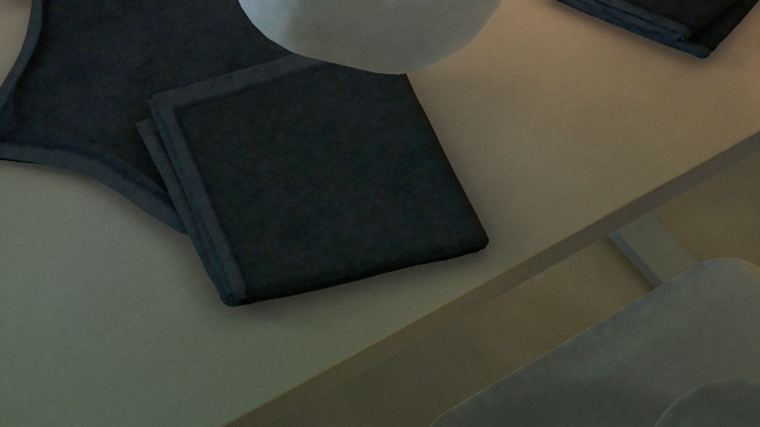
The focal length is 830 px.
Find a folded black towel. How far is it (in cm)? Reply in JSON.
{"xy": [257, 209], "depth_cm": 46.4}
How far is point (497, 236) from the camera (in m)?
0.465
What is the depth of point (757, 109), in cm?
50.8
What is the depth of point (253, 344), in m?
0.435
